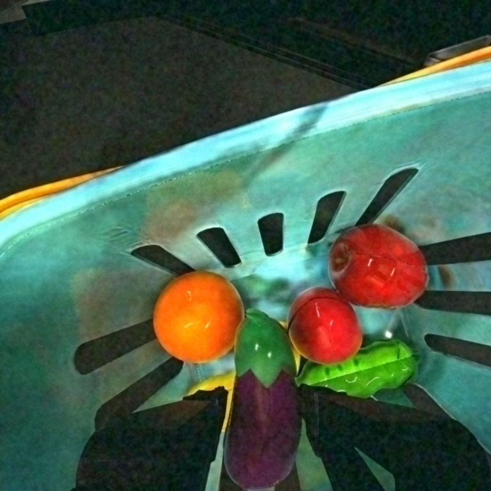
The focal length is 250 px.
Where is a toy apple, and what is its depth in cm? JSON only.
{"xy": [367, 243], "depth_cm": 14.9}
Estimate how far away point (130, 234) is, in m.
0.11
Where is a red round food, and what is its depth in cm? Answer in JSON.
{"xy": [331, 344], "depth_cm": 14.7}
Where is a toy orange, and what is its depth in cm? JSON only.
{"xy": [208, 318], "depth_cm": 14.5}
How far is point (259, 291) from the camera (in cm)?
20.2
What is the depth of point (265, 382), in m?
0.10
